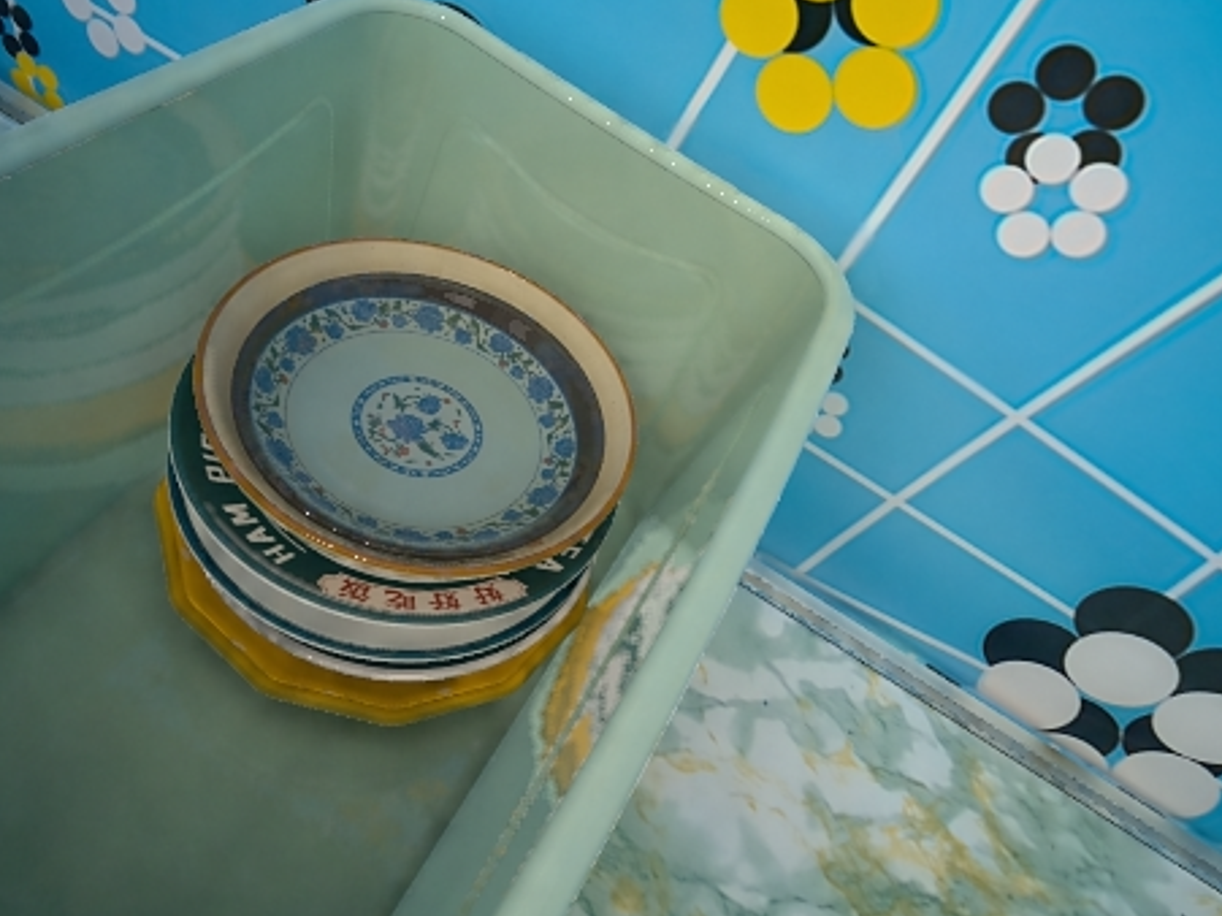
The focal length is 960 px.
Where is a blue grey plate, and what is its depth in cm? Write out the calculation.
Position in the image: (383, 399)
Opposite edges: (236, 356), (598, 477)
Size in pixels = √((598 − 236)² + (477 − 356)²) = 382 px
Physical size ≈ 15.0 cm
Depth = focal length × physical size ÷ size in pixels = 960 × 15.0 ÷ 382 = 37.7 cm
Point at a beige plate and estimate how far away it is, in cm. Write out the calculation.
Position in the image: (239, 310)
Opposite edges: (198, 409), (633, 409)
Size in pixels = 633 − 198 = 435 px
Physical size ≈ 17.5 cm
Depth = focal length × physical size ÷ size in pixels = 960 × 17.5 ÷ 435 = 38.6 cm
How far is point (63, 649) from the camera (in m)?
0.38
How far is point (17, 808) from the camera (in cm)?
34.5
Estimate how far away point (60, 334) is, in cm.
33.5
